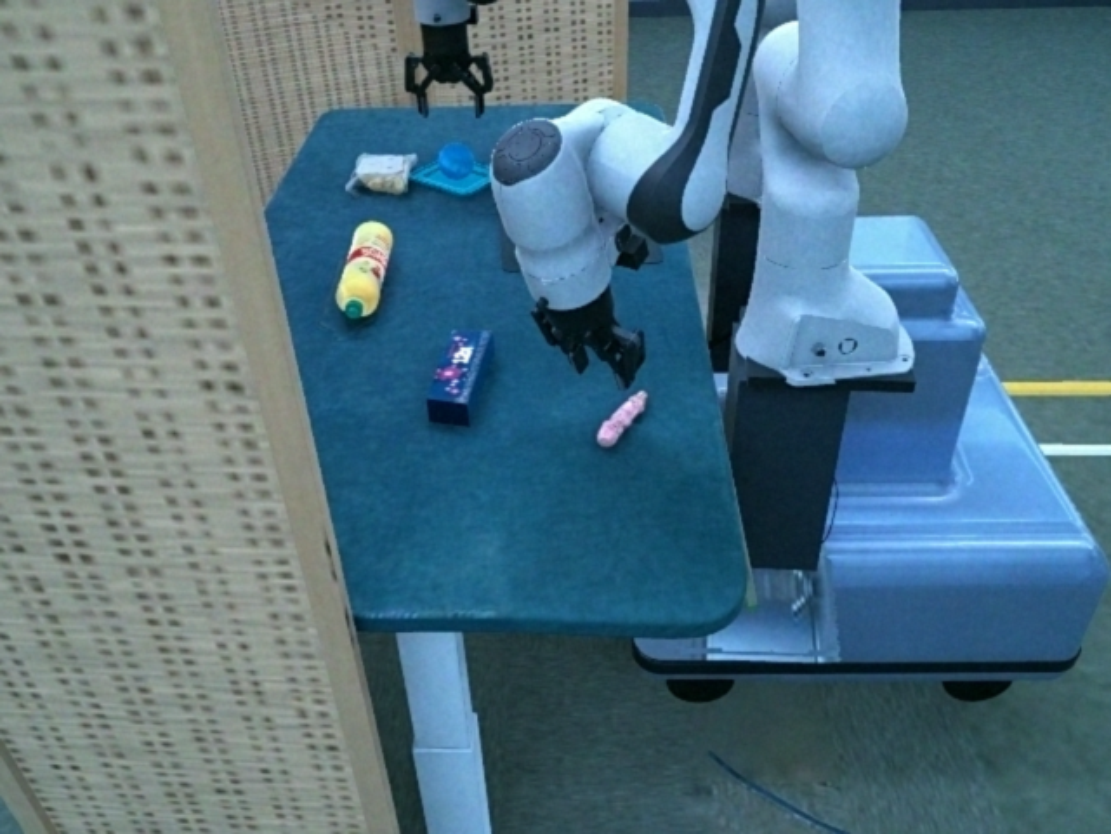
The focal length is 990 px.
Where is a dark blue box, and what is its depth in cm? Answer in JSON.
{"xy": [464, 362], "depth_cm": 124.0}
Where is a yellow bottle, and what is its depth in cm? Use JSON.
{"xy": [368, 275], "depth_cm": 138.9}
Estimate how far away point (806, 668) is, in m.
1.593
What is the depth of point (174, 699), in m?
1.039
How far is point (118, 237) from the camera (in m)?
0.711
